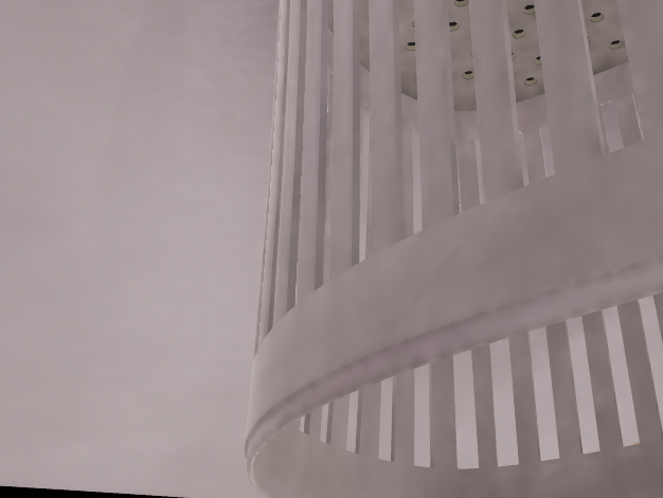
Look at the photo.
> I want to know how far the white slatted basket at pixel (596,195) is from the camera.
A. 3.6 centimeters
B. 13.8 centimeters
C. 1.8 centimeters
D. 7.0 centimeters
D. 7.0 centimeters
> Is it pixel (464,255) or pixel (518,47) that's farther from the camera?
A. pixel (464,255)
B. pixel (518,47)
B. pixel (518,47)
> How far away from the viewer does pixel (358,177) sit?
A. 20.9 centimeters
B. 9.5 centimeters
B. 9.5 centimeters
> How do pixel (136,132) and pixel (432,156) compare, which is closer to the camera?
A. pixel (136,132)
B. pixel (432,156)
B. pixel (432,156)
